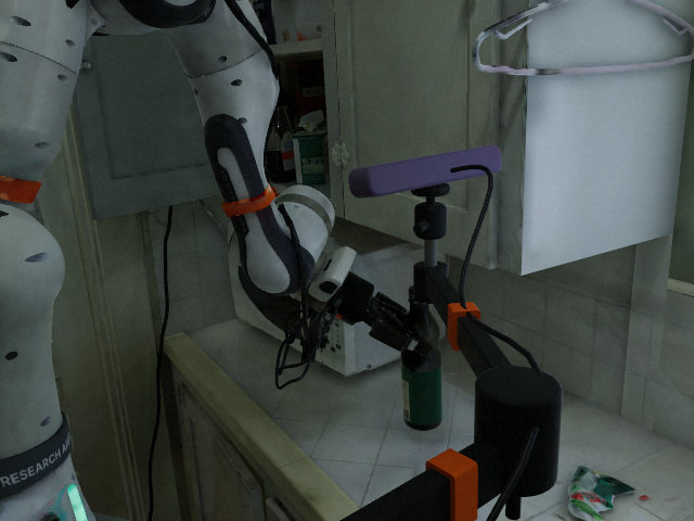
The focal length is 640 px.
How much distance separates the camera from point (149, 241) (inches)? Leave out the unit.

58.2

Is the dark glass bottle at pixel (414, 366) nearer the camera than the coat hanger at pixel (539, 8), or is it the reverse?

coat hanger

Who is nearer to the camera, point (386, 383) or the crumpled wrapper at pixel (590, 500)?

crumpled wrapper at pixel (590, 500)

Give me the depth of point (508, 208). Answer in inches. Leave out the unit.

32.6

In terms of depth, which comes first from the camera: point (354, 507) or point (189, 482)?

point (354, 507)

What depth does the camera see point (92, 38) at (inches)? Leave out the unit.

47.9

